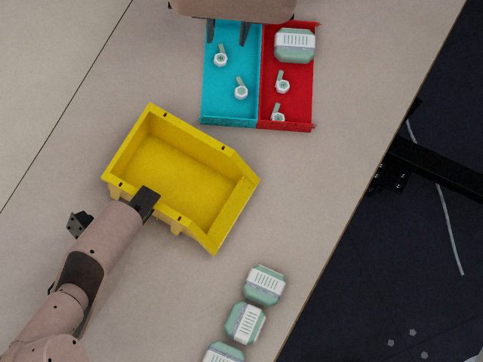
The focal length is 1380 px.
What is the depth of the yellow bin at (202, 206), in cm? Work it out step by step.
Real span: about 17.2 cm
Edge pixels: (122, 144), (240, 213)
Span in pixels = sqrt((240 - 122)^2 + (213 - 144)^2) = 137 px
Distance = focal length * real span / span in pixels = 1380 * 17.2 / 137 = 173.3 cm
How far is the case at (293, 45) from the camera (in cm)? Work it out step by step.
Real span: about 5.4 cm
Edge pixels: (273, 44), (315, 47)
Span in pixels = sqrt((315 - 273)^2 + (47 - 44)^2) = 42 px
Distance = focal length * real span / span in pixels = 1380 * 5.4 / 42 = 177.4 cm
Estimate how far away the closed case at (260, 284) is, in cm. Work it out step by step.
Real span: about 4.7 cm
Edge pixels: (246, 278), (281, 293)
Span in pixels = sqrt((281 - 246)^2 + (293 - 278)^2) = 38 px
Distance = focal length * real span / span in pixels = 1380 * 4.7 / 38 = 170.7 cm
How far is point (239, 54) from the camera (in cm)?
181.8
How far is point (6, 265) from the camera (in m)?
1.720
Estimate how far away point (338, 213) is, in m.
1.762
